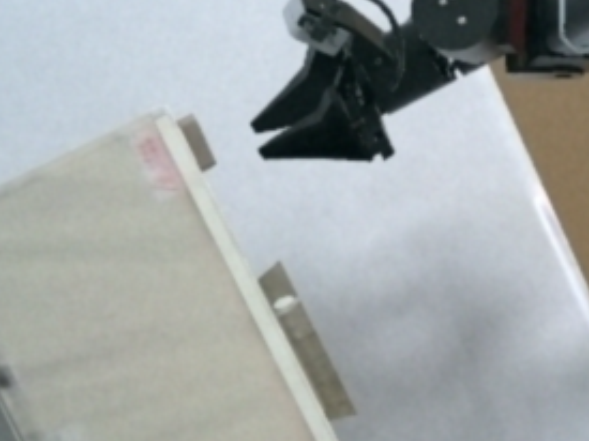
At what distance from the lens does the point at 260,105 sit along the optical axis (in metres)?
4.558

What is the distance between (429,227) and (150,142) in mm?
297

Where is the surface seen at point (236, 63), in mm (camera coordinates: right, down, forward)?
(-46, -124, 4564)

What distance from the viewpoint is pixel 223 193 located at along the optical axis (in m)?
4.546

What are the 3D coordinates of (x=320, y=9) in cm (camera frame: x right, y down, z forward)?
(1.9, -15.7, 429.5)

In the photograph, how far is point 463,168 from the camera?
4.548 m

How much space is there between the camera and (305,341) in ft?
14.226

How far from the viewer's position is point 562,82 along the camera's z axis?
5311 mm

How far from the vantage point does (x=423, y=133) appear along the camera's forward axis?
4.553m

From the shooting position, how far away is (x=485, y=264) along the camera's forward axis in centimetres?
453.5

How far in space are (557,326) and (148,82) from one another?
1.234 feet

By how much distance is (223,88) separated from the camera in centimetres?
456.0
